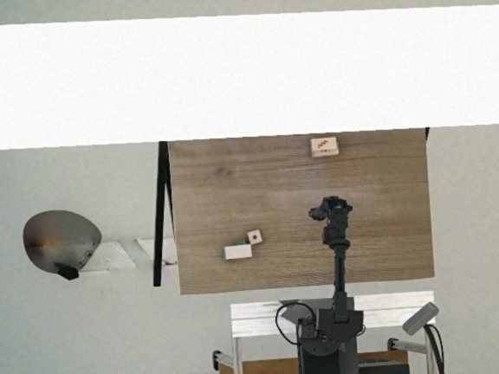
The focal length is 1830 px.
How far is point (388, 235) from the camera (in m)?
4.477
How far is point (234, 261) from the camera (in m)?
4.410
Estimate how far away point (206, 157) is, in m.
4.411
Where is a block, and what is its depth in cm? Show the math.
Position in the image: (324, 142)
Edges: (311, 145), (336, 142)
Span in pixels = √((336 - 311)² + (145 - 142)²) = 25 px
Actual span ≈ 6.1 cm
Depth = focal length × actual span / span in pixels = 1830 × 6.1 / 25 = 446.5 cm
